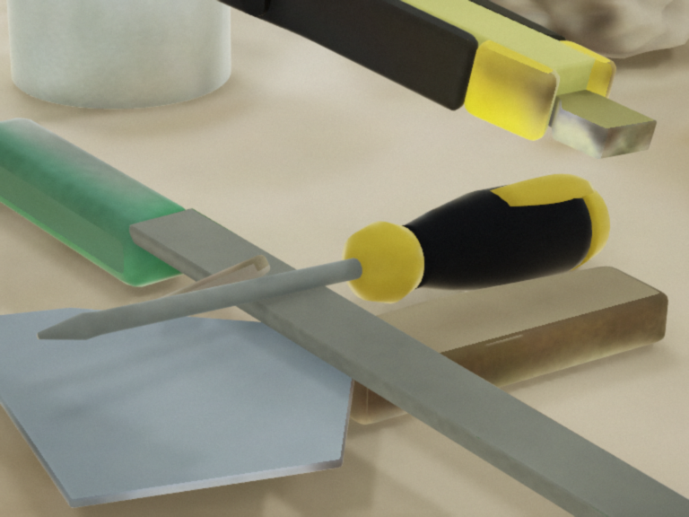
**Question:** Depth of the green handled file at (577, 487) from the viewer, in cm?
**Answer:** around 37.6 centimeters

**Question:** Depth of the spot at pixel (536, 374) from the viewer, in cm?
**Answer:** around 45.7 centimeters

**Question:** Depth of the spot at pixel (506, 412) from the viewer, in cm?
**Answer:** around 40.4 centimeters

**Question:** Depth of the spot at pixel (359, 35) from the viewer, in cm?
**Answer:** around 41.7 centimeters

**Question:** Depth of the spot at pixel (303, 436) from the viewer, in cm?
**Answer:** around 40.2 centimeters

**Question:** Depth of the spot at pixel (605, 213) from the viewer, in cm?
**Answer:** around 51.4 centimeters

